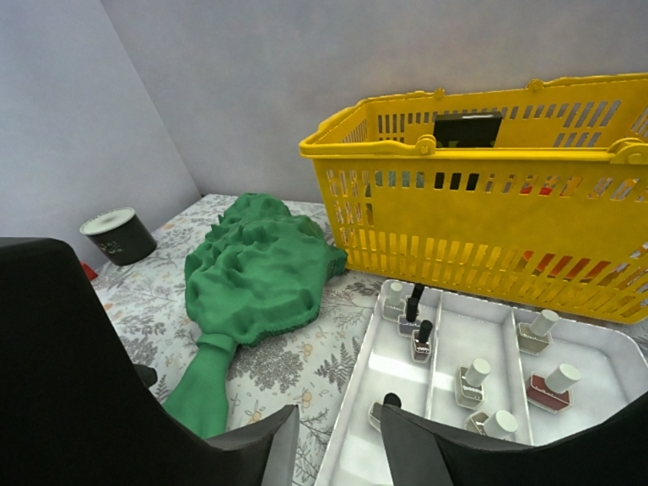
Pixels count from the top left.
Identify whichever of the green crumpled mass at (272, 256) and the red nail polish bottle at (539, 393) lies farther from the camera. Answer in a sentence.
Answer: The green crumpled mass is further.
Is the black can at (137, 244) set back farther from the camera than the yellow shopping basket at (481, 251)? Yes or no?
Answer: yes
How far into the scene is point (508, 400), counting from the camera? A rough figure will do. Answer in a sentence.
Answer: It's about 25 cm away.
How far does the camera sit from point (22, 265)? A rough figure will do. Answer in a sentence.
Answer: Point (22, 265) sits about 1 cm away.
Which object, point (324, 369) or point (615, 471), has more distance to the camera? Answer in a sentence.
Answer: My answer is point (324, 369).
